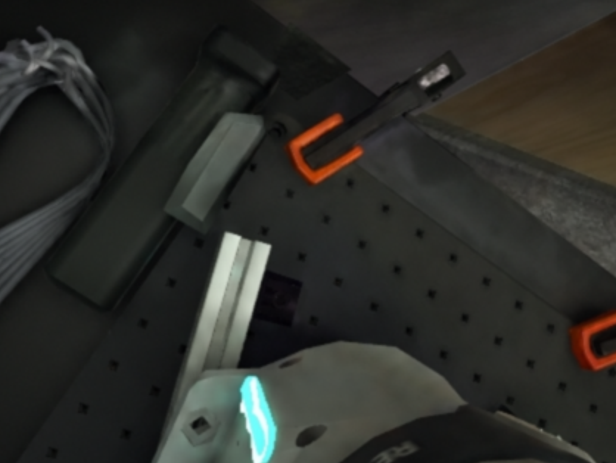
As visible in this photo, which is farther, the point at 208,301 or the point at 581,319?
the point at 581,319

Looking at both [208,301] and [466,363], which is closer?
[208,301]

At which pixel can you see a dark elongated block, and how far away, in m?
(180, 149), 0.312 m

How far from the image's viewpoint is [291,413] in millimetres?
227

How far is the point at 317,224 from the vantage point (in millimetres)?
348

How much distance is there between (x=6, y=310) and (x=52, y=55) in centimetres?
13.3

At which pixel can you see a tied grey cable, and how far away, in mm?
(55, 61), 305 mm

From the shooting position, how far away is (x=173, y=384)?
0.325m

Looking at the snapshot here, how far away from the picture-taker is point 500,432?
178mm

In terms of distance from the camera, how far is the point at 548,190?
1.241 m

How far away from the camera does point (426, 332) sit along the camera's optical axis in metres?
0.359

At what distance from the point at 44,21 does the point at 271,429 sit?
10.04 inches

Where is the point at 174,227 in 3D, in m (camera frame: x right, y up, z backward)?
(-0.074, 0.002, -0.343)

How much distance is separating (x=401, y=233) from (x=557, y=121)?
0.692 m

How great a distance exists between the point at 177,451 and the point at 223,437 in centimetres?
2.1

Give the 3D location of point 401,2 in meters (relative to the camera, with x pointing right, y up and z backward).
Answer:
(0.105, 0.256, -0.686)

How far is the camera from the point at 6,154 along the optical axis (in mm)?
326

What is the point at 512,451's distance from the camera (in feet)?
0.547

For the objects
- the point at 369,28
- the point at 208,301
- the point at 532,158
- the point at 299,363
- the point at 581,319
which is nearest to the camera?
the point at 299,363
